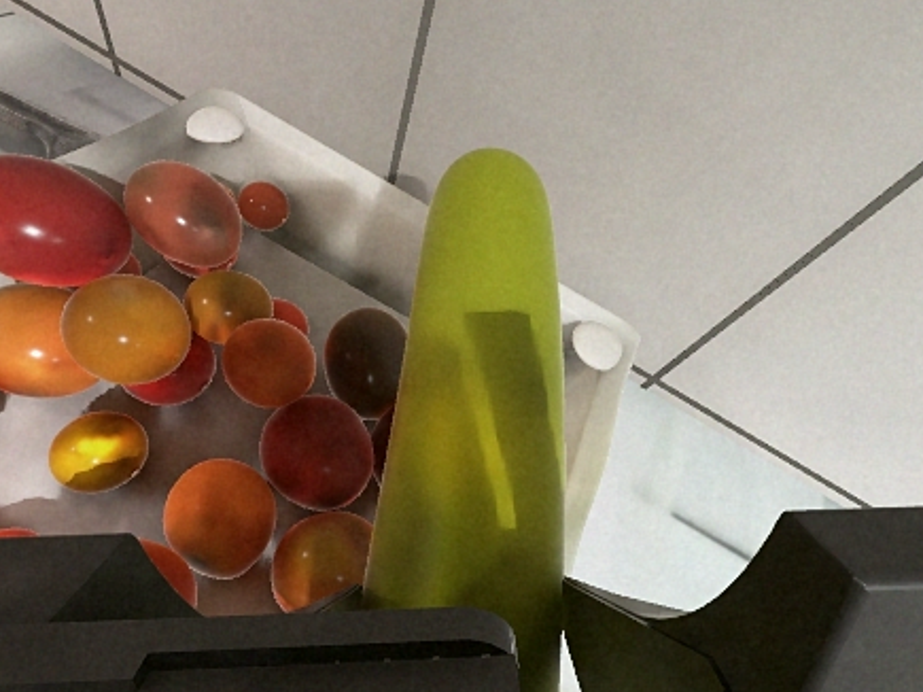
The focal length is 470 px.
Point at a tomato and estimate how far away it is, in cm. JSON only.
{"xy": [41, 243], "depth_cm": 25.1}
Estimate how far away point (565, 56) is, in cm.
33.4
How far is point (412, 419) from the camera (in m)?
0.15
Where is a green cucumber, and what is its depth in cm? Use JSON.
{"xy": [469, 544], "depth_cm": 12.9}
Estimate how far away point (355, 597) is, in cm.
13.7
